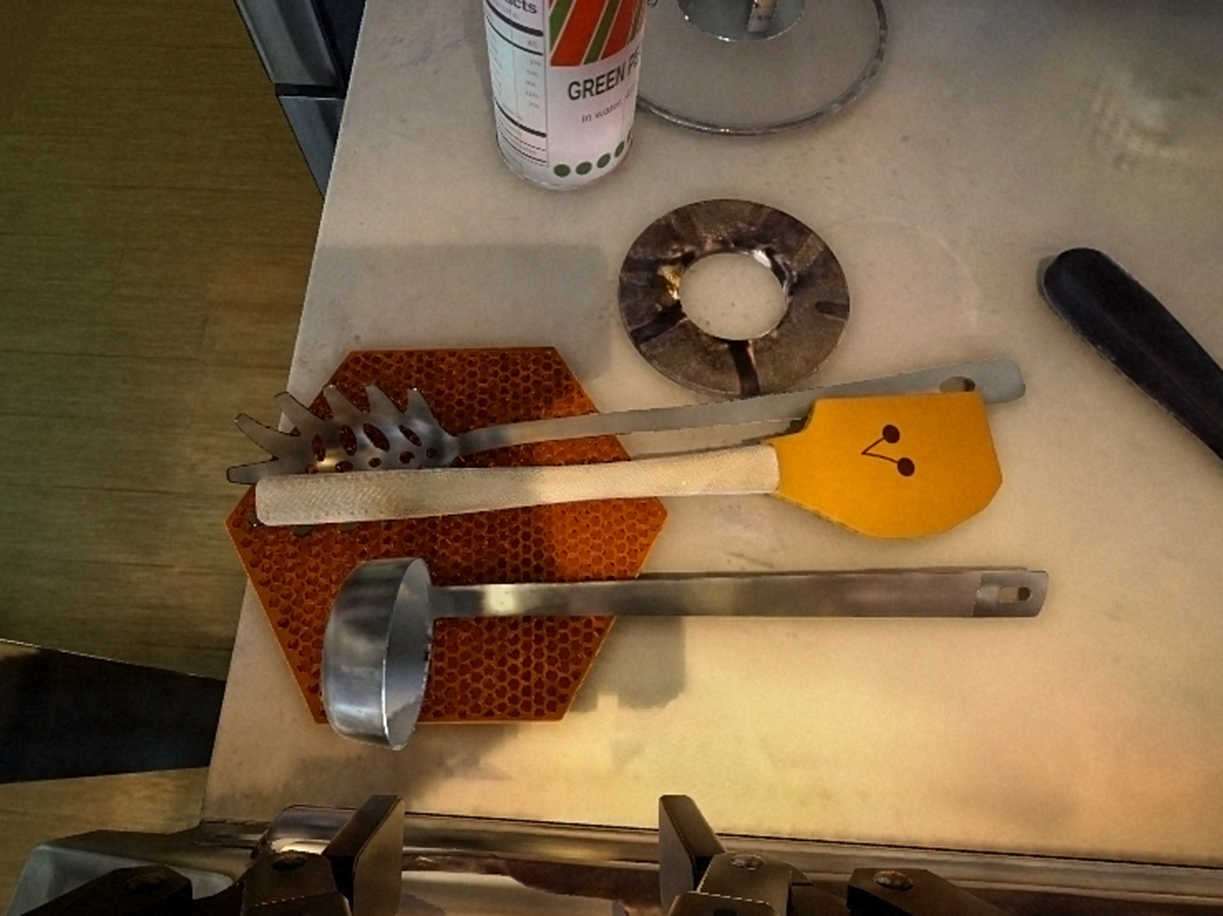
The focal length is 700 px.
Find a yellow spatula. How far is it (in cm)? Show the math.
Pixel: (918, 473)
Edge pixels: (255, 498), (998, 462)
Span in the image = sqrt((998 - 255)^2 + (498 - 462)^2) = 744 px
True span ≈ 31.8 cm
Depth = focal length * true span / span in the image = 700 * 31.8 / 744 = 29.9 cm
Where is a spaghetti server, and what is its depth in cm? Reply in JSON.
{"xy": [989, 377], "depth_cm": 32.6}
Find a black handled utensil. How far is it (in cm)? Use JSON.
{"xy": [1087, 286], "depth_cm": 32.7}
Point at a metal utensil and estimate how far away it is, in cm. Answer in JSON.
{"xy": [379, 697], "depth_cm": 22.2}
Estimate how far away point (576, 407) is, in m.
0.327
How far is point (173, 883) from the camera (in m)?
0.098
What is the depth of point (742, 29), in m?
0.384
